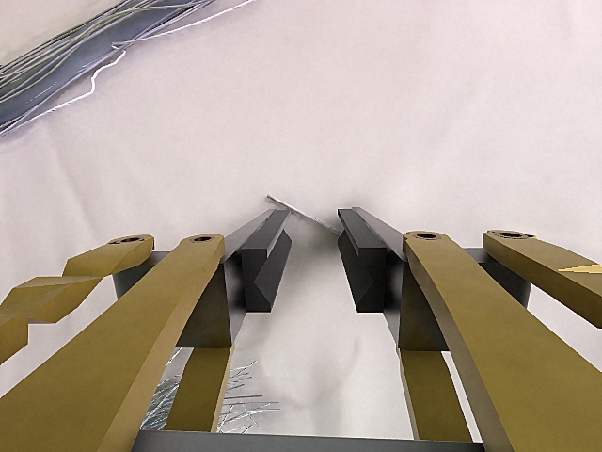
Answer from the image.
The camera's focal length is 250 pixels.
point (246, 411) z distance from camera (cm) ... 14
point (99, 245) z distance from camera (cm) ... 15
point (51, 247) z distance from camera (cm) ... 15
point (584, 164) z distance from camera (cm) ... 13
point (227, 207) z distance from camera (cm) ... 14
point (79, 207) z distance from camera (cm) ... 15
